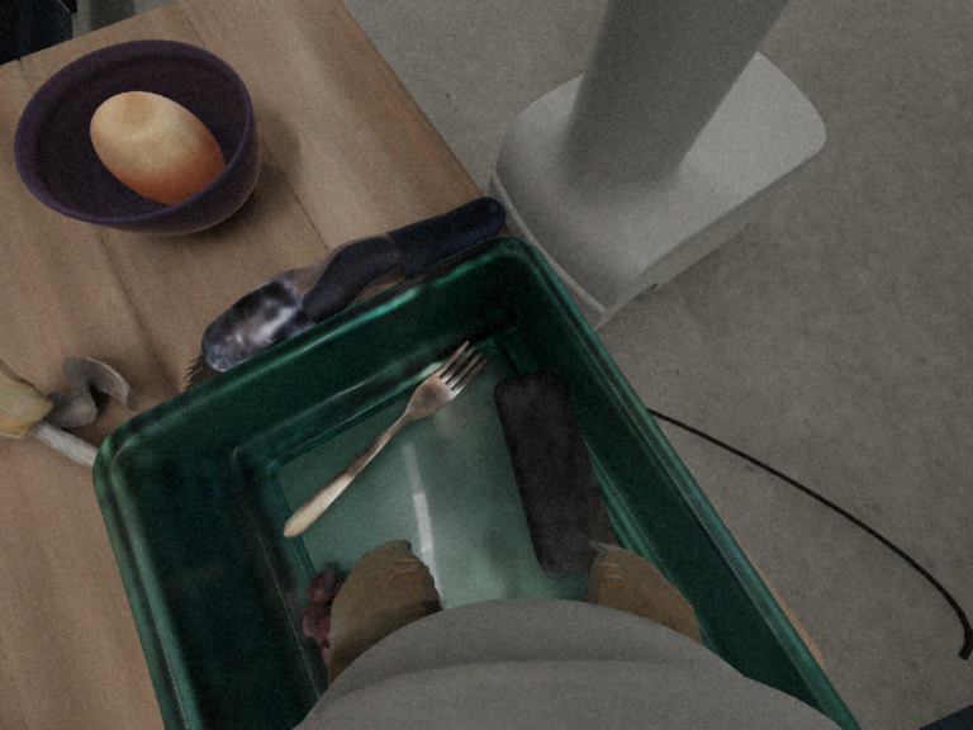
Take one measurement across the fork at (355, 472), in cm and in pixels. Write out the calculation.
True size: about 15.0 cm
Edge pixels: (291, 537), (448, 380)
Apparent size = sqrt((448 - 291)^2 + (537 - 380)^2) = 222 px
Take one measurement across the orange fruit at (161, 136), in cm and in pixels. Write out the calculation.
True size: about 6.9 cm
Edge pixels: (119, 179), (188, 111)
Apparent size = sqrt((188 - 119)^2 + (179 - 111)^2) = 97 px
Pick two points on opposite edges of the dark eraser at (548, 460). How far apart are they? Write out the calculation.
True size: about 12.5 cm
Edge pixels: (522, 375), (583, 571)
Apparent size = sqrt((583 - 522)^2 + (571 - 375)^2) = 205 px
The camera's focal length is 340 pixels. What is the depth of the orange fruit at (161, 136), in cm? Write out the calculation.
Distance = focal length * true size / apparent size = 340 * 6.9 / 97 = 24.2 cm
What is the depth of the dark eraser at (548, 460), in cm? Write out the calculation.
Distance = focal length * true size / apparent size = 340 * 12.5 / 205 = 20.7 cm
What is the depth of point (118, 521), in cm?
16.9
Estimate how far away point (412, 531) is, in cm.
23.6
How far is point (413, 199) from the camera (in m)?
0.30
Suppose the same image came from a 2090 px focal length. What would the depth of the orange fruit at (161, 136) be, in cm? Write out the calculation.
Distance = focal length * true size / apparent size = 2090 * 6.9 / 97 = 148.7 cm
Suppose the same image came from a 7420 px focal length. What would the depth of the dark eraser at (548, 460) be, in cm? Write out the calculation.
Distance = focal length * true size / apparent size = 7420 * 12.5 / 205 = 452.4 cm
